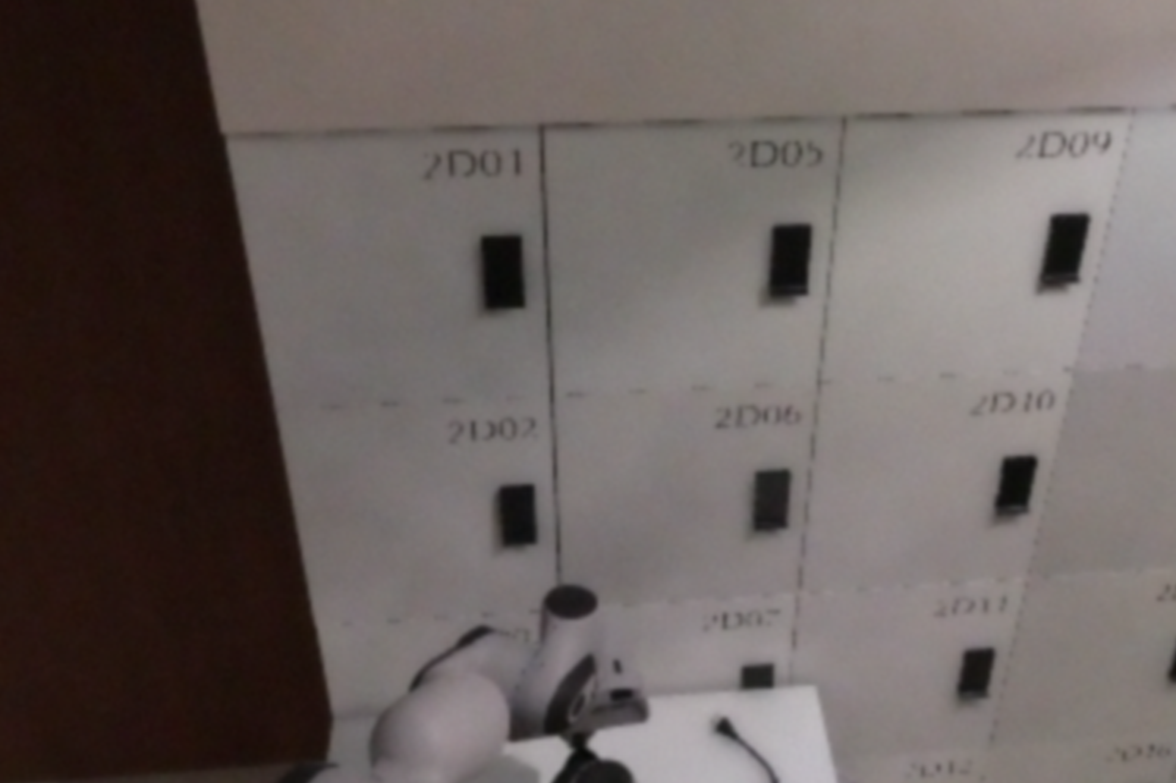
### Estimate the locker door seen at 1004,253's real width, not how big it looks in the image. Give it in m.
About 0.38 metres.

